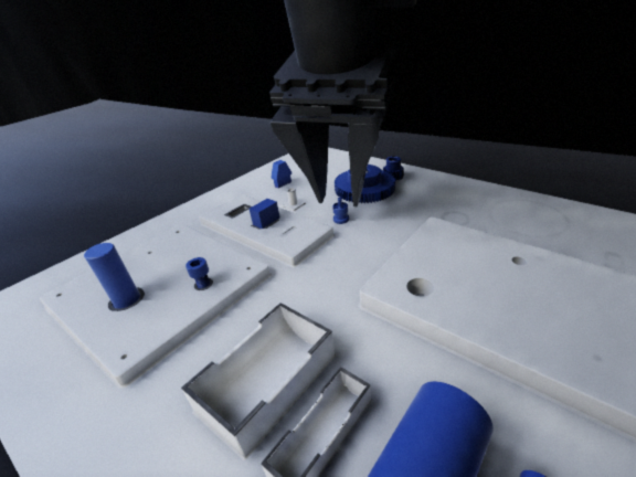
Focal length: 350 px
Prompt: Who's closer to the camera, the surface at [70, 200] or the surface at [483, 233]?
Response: Looks like the surface at [483, 233].

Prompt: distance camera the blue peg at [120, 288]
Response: Roughly 0.233 m from the viewpoint.

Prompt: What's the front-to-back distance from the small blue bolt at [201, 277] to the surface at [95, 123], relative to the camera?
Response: Something like 0.457 m.

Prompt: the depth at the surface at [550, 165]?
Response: The surface at [550, 165] sits about 0.384 m away.

